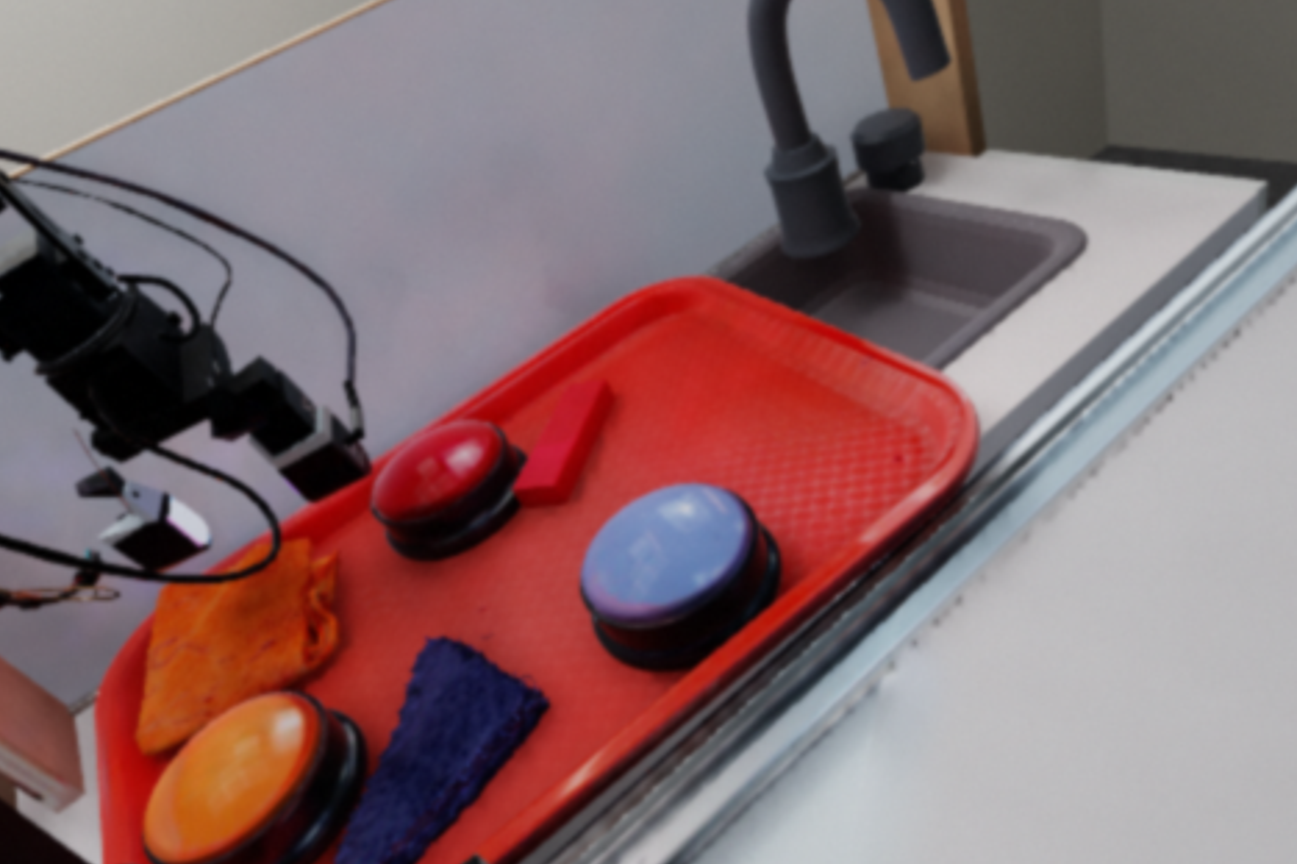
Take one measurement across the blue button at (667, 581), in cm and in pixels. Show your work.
Physical size ~ 8.0 cm
Edges: (597, 639), (752, 511)
Size in pixels = sqrt((752 - 597)**2 + (639 - 511)**2) = 201 px
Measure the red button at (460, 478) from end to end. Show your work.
Physical size ~ 7.9 cm
Edges: (391, 548), (505, 435)
Size in pixels = sqrt((505 - 391)**2 + (548 - 435)**2) = 161 px
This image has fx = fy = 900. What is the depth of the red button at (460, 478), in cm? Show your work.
Distance = focal length * physical size / size in pixels = 900 * 7.9 / 161 = 44.2 cm
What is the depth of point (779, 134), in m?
0.550
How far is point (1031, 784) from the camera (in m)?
0.277
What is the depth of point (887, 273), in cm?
64.0
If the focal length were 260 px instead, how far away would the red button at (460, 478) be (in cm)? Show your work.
Distance = focal length * physical size / size in pixels = 260 * 7.9 / 161 = 12.8 cm
